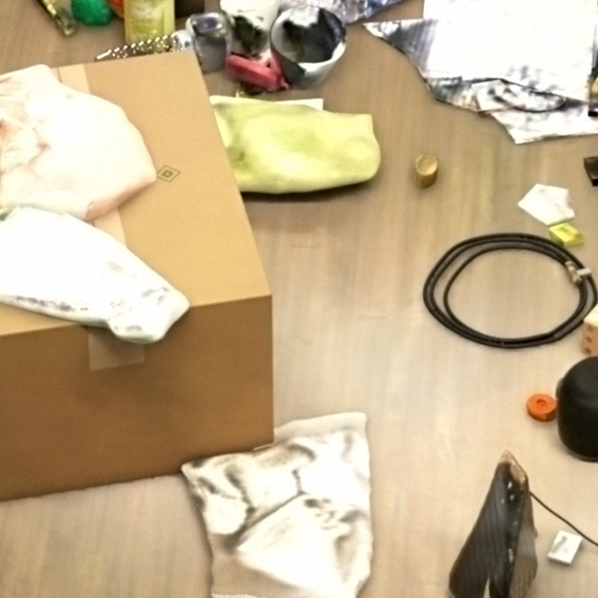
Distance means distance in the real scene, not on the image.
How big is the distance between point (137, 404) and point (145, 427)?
0.04 metres

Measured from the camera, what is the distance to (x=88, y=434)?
13.216ft

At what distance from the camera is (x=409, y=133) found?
4.57 m

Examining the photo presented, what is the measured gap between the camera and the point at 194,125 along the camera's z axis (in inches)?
164.11

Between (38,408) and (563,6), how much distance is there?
3.732 ft

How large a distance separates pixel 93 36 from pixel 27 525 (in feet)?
3.02

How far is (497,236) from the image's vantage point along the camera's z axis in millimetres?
4412

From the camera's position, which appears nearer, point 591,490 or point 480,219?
point 591,490

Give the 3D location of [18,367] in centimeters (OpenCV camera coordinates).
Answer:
(-31.7, 7.7, 393.5)

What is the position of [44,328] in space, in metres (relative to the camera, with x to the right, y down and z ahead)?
(-0.285, 0.032, 3.906)

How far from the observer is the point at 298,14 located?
464.4 cm

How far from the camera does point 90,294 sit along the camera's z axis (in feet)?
12.81

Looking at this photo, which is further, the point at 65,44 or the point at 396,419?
the point at 65,44

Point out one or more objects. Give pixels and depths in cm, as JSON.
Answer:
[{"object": "black cable coil", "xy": [577, 274], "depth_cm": 434.4}, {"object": "pale pink cloth", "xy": [10, 128], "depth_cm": 408.8}, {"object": "white cloth", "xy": [285, 497], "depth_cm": 404.1}, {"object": "white sheets", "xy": [547, 37], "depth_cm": 469.7}]

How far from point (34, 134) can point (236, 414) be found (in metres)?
0.40

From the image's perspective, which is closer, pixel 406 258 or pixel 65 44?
pixel 406 258

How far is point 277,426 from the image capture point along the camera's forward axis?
13.663ft

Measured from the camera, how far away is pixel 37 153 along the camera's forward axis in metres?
4.05
